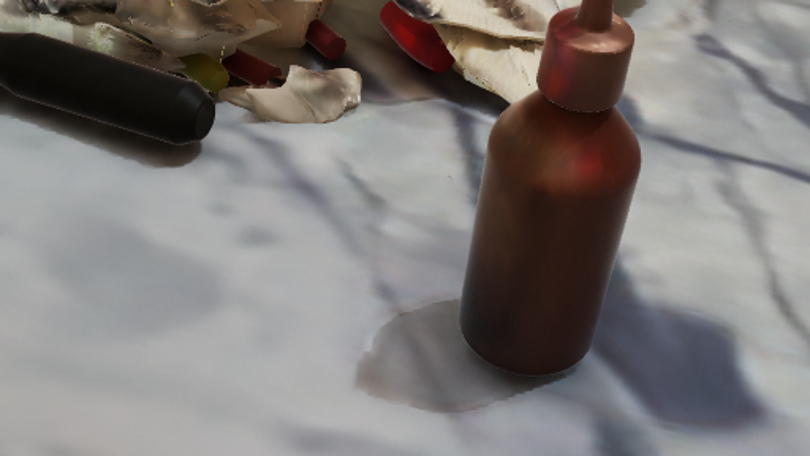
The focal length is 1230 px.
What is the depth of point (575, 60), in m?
0.33
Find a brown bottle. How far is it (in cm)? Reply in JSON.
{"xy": [546, 287], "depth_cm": 37.1}
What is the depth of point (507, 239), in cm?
36.6
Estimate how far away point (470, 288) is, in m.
0.39
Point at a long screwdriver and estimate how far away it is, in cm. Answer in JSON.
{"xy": [113, 94], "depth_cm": 45.9}
